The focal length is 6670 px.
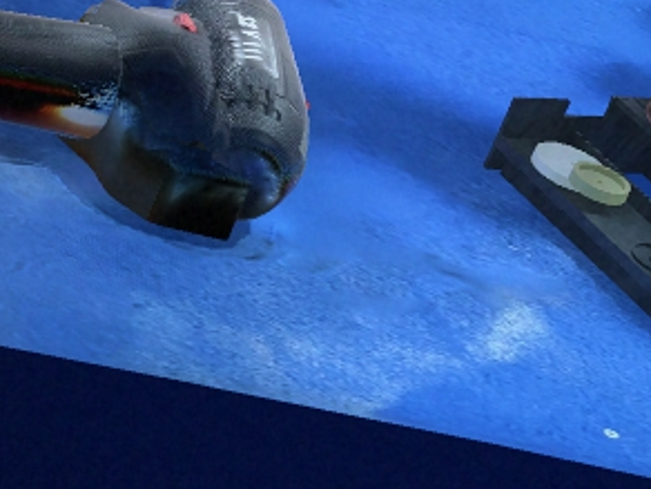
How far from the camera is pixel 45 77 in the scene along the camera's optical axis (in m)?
2.360

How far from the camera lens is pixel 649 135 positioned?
253.3 centimetres

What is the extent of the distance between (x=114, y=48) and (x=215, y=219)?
71 millimetres

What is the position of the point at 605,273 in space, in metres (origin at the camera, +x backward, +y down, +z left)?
(-2.482, 0.011, -0.104)

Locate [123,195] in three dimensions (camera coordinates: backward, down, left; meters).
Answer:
(-2.365, -0.017, 0.072)

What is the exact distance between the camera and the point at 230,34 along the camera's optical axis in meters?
2.411

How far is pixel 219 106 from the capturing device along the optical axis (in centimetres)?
236.2

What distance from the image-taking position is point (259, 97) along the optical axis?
237.3cm

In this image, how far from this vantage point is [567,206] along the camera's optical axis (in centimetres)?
249.2

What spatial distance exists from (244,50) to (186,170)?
0.066m

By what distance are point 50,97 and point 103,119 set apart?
2.3 centimetres

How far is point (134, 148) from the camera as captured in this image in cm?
235.9

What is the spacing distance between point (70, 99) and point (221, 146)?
0.057m

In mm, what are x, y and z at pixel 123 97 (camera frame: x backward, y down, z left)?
(-2372, -52, 72)

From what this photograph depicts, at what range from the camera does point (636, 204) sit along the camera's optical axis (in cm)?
251.0

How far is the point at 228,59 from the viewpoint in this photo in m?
2.392
